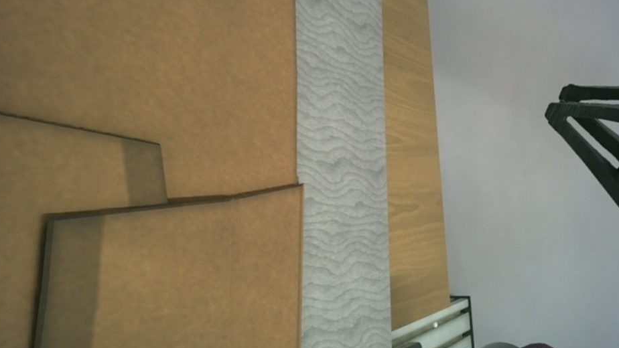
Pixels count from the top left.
[request] Who is nearer to the camera, point (x=326, y=174) or point (x=617, y=251)?
[reply] point (x=326, y=174)
[request] depth of point (x=472, y=26)
In centimeters, please. Just the number.
[reply] 85.3
[request] What's the distance from my viewpoint to point (x=504, y=282) (centimeters)? Just the number.
[reply] 82.5
[request] Which is closest to the camera between point (x=176, y=63) and point (x=126, y=285)?
[reply] point (x=126, y=285)
